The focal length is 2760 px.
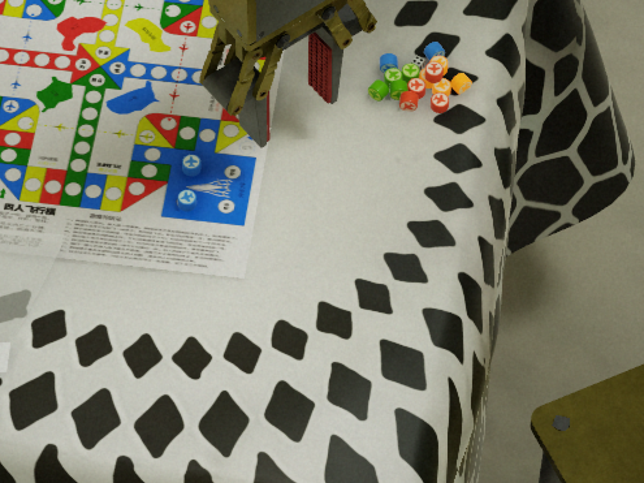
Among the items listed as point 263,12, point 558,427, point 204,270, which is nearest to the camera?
point 263,12

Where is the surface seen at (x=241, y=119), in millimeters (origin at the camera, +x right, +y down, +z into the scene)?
(-51, -77, 1745)

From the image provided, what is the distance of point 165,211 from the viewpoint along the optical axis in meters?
1.767

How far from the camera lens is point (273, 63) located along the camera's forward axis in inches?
65.83

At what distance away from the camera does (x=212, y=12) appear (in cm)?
165.0

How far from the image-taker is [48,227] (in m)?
1.760

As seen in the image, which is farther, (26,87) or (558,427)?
(558,427)

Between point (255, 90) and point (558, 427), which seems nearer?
point (255, 90)

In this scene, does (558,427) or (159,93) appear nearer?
(159,93)

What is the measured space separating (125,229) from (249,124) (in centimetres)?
10.6

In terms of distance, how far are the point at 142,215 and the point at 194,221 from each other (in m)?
0.034

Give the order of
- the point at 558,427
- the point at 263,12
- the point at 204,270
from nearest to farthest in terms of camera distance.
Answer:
1. the point at 263,12
2. the point at 204,270
3. the point at 558,427

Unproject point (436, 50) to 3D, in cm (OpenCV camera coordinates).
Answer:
(7.6, -12.7, 182.7)

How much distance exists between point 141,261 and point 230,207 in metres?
0.070

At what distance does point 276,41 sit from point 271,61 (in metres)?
0.018

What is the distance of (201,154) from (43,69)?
0.126 meters

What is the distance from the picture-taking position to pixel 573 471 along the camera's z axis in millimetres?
1933

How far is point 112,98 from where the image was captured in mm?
1816

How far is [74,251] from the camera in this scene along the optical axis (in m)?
1.750

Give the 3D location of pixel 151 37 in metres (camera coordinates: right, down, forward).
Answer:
(-0.114, -0.137, 1.844)

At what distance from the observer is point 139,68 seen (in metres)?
1.830

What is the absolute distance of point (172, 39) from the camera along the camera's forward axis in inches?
72.57

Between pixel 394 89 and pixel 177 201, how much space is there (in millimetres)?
164
